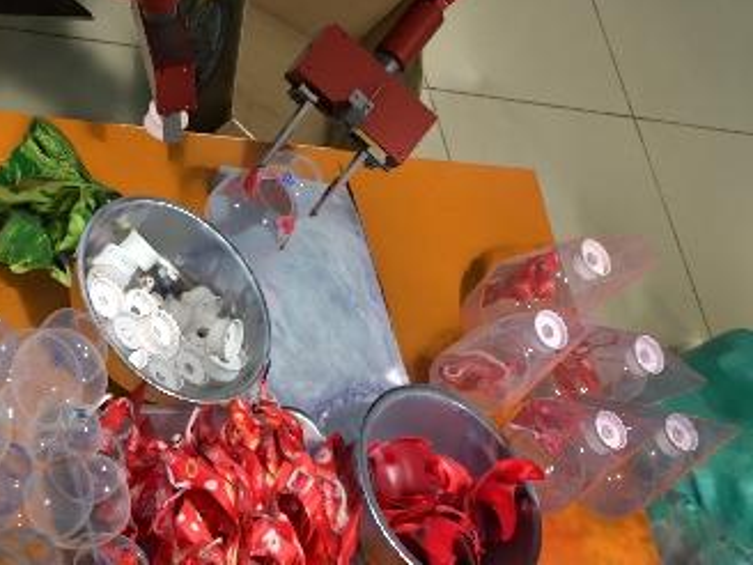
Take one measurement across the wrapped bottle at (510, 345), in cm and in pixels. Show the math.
True size ≈ 9.3 cm
Opposite edges: (489, 322), (541, 379)
Apparent size = sqrt((541 - 489)^2 + (379 - 322)^2) = 77 px
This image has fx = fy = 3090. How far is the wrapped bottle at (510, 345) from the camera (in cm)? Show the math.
Depth = focal length * true size / apparent size = 3090 * 9.3 / 77 = 373.2 cm
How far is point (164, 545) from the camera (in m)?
3.163
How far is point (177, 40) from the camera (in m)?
3.272
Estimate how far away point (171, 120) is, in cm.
338.9
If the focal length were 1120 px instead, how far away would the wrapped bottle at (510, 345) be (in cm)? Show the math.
Depth = focal length * true size / apparent size = 1120 * 9.3 / 77 = 135.3 cm
